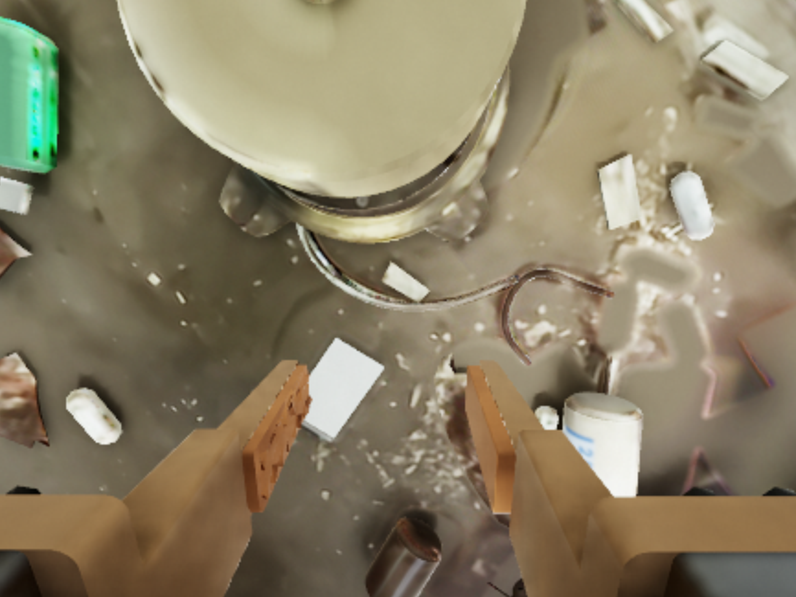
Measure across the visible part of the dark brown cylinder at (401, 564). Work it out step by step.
Physical size ≈ 2.3 cm
Edge pixels: (379, 551), (426, 580)
Size in pixels = √((426 − 379)² + (580 − 551)²) = 55 px
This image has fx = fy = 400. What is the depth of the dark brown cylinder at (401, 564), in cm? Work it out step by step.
Depth = focal length × physical size ÷ size in pixels = 400 × 2.3 ÷ 55 = 16.7 cm
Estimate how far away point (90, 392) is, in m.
0.174
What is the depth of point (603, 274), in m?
0.171
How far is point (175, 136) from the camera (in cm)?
16.3
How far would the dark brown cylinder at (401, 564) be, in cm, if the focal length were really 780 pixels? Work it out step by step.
Depth = focal length × physical size ÷ size in pixels = 780 × 2.3 ÷ 55 = 32.6 cm
